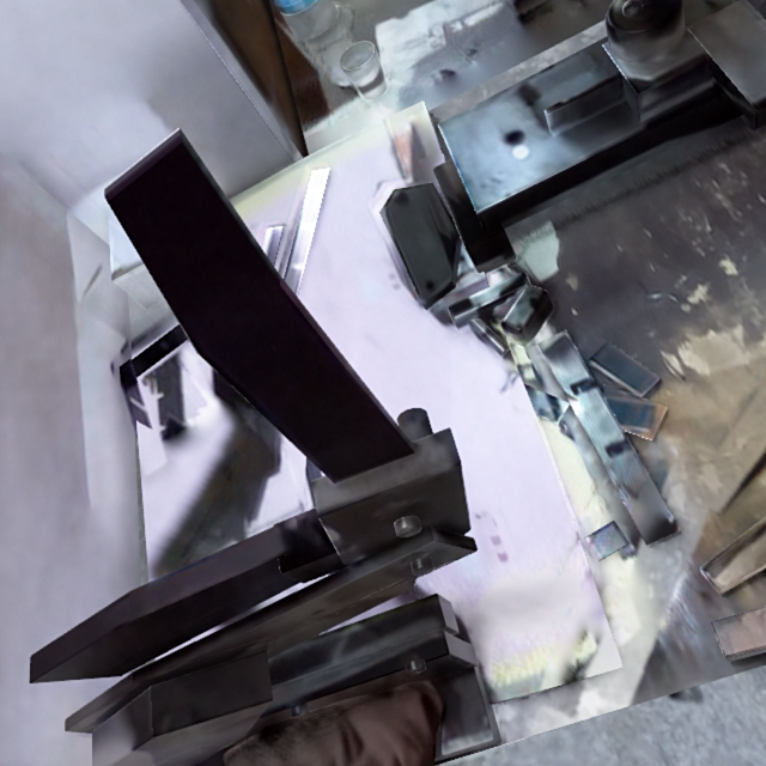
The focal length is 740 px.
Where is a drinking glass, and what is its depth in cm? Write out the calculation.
Pixel: (371, 74)
Opposite edges: (348, 76), (381, 65)
Size in pixels = √((381 - 348)² + (76 - 65)²) = 35 px
Real size ≈ 4.4 cm
Distance = focal length · real size / size in pixels = 740 · 4.4 / 35 = 93.0 cm
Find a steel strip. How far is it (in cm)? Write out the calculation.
Pixel: (587, 389)
Opposite edges: (554, 335), (663, 537)
Size in pixels = √((663 - 554)² + (537 - 335)²) = 230 px
Real size ≈ 18.4 cm
Distance = focal length · real size / size in pixels = 740 · 18.4 / 230 = 59.2 cm
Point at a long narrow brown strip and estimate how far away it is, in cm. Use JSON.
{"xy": [749, 561], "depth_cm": 46.7}
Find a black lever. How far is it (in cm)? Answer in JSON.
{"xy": [214, 253], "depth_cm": 21.2}
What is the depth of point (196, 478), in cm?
68.2
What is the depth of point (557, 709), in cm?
49.2
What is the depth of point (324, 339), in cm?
25.8
